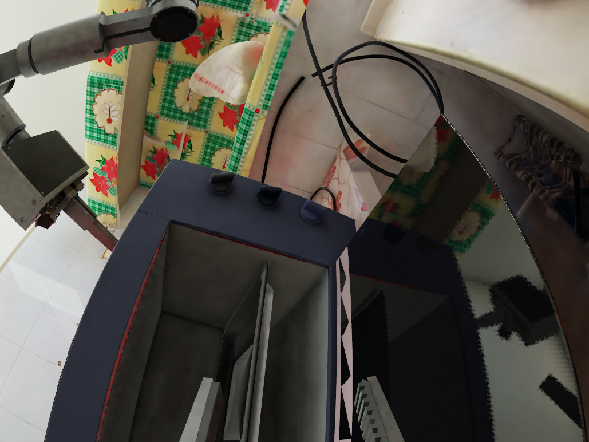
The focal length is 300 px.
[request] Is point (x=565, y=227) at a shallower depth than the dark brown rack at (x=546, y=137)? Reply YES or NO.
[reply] NO
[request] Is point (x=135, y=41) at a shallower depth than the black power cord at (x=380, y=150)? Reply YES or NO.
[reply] YES
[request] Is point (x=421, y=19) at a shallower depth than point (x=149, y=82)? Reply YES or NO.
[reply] YES
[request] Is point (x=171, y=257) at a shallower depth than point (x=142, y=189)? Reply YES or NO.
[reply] YES
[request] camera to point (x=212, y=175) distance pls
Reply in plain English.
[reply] Along the camera's viewing axis, point (x=212, y=175) is 37.9 cm out.
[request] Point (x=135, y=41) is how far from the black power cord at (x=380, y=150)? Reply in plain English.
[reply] The black power cord at (x=380, y=150) and point (x=135, y=41) are 46.3 cm apart.
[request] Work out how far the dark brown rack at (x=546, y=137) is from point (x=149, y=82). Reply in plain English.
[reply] The segment joining the dark brown rack at (x=546, y=137) and point (x=149, y=82) has a length of 110.7 cm.
